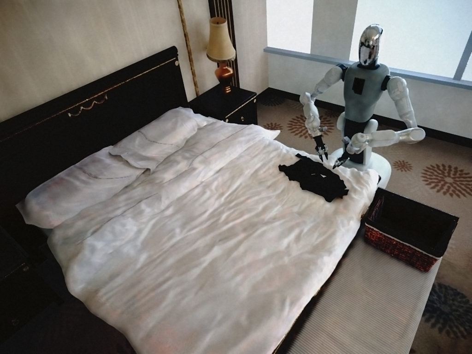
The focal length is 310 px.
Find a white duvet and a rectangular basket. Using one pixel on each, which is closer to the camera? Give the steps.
White duvet: at (250, 258), depth ≈ 175.6 cm
Rectangular basket: at (412, 224), depth ≈ 195.7 cm
Compare the depths: 175.6 < 195.7
Closer to the camera: white duvet
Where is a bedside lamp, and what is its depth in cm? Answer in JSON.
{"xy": [223, 47], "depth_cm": 293.5}
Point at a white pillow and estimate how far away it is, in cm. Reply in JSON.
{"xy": [110, 177], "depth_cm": 237.2}
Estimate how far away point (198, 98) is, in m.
3.364
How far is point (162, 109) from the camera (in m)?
3.052
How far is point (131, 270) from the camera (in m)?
1.806
